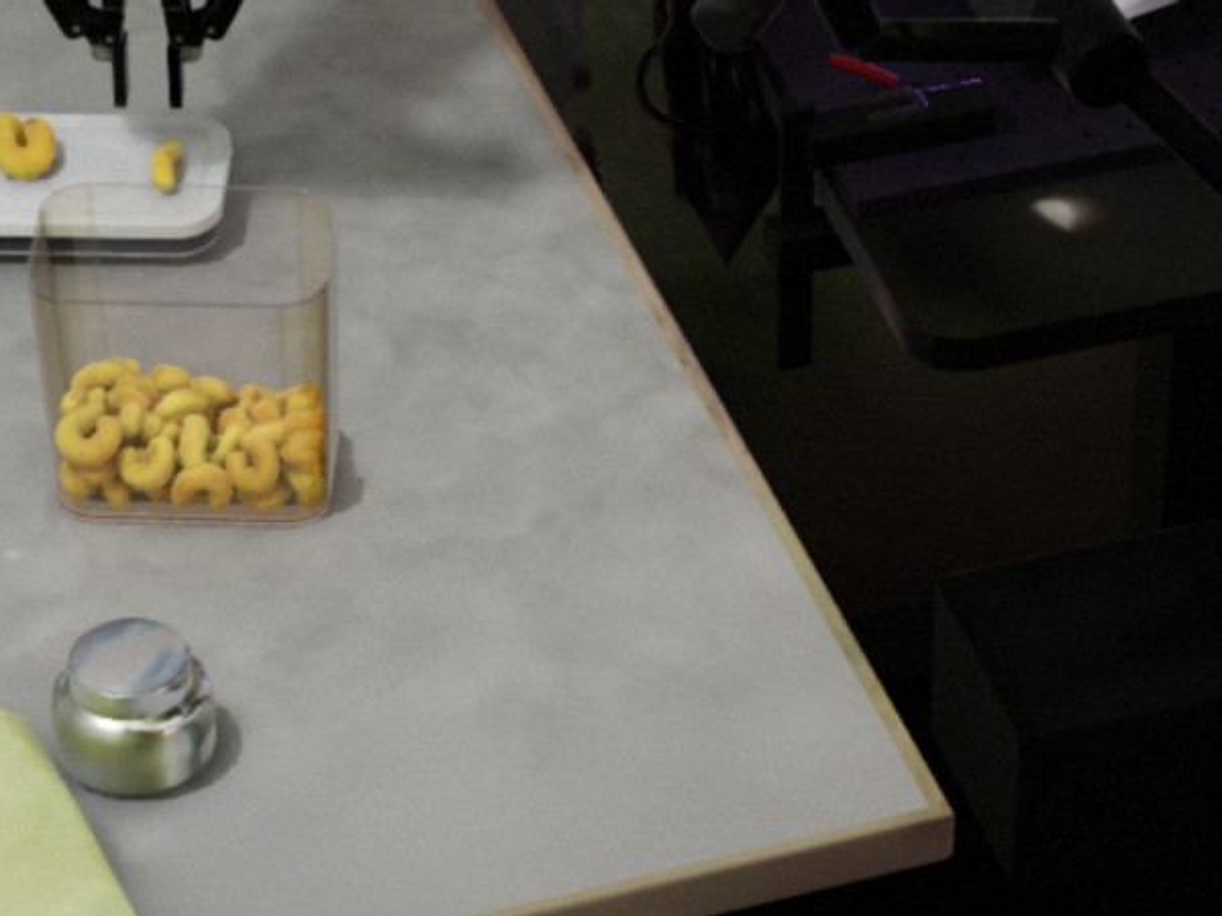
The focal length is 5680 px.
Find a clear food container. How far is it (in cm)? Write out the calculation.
Pixel: (237, 339)
Edge pixels: (181, 183), (181, 524)
Size in pixels = 524 - 183 = 341 px
True size ≈ 18.0 cm
Depth = focal length × true size / size in pixels = 5680 × 18.0 / 341 = 299.8 cm
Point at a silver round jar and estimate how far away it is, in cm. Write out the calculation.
Pixel: (160, 749)
Edge pixels: (55, 734), (213, 719)
Size in pixels = √((213 - 55)² + (734 - 719)²) = 159 px
True size ≈ 8.0 cm
Depth = focal length × true size / size in pixels = 5680 × 8.0 / 159 = 285.8 cm
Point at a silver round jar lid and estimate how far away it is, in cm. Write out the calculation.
Pixel: (105, 672)
Edge pixels: (69, 673), (189, 660)
Size in pixels = √((189 - 69)² + (673 - 660)²) = 121 px
True size ≈ 6.0 cm
Depth = focal length × true size / size in pixels = 5680 × 6.0 / 121 = 281.7 cm
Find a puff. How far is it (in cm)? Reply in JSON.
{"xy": [41, 143], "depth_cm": 319.2}
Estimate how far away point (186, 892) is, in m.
2.793
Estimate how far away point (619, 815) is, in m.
2.826
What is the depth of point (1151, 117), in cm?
282.1
